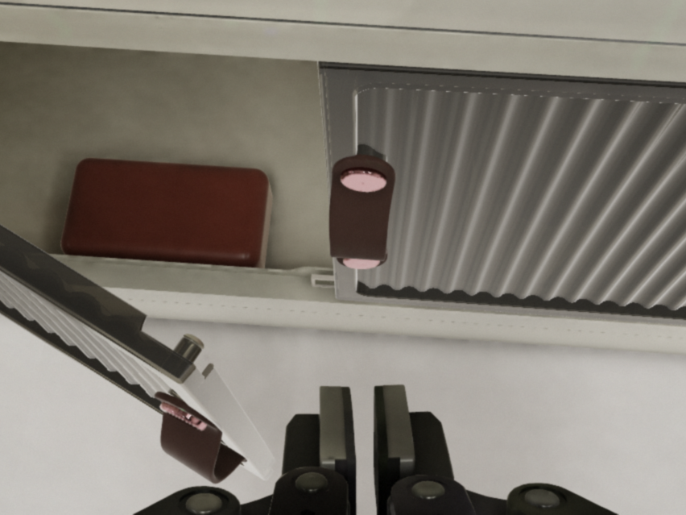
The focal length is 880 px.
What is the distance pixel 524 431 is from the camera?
440 millimetres

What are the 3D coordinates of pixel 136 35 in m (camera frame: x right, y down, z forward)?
(-0.051, -0.055, 0.221)

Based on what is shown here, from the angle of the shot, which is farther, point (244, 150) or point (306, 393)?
point (244, 150)

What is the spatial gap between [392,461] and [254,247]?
0.288m

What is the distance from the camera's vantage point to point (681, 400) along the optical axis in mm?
444

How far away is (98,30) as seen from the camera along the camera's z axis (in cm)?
22.0

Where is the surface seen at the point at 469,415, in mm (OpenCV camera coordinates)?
(64, 80, 444)

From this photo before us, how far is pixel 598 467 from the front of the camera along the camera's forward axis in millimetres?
433

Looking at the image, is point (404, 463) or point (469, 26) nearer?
point (404, 463)

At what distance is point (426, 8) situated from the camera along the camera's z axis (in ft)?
0.660

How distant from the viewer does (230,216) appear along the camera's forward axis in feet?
1.434

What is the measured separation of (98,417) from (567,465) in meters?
0.235

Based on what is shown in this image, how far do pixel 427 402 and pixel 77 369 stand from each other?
0.180 metres

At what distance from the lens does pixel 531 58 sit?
8.52 inches

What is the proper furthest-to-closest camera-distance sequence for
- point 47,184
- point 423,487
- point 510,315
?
point 47,184, point 510,315, point 423,487

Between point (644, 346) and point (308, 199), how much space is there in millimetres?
191

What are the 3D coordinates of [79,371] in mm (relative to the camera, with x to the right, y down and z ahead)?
(-135, 59, 455)

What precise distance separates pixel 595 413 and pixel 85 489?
0.256 m

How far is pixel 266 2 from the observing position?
0.668 feet

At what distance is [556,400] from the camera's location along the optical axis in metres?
0.446

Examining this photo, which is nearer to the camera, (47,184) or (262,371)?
(262,371)

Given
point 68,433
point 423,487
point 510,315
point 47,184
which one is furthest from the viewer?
point 47,184
